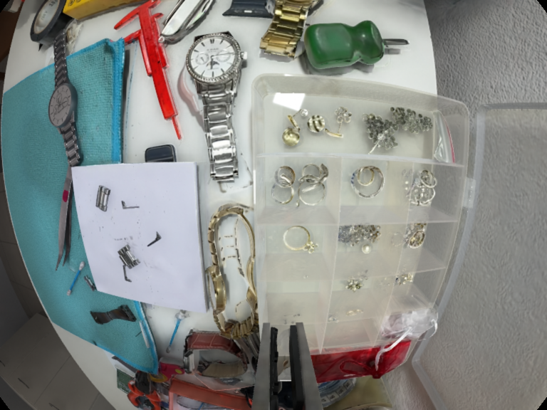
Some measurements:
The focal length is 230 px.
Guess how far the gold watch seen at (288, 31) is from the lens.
4.4 inches
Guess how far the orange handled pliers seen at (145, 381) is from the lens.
8.0 inches
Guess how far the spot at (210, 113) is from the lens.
5.3 inches
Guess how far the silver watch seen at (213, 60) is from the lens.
4.7 inches
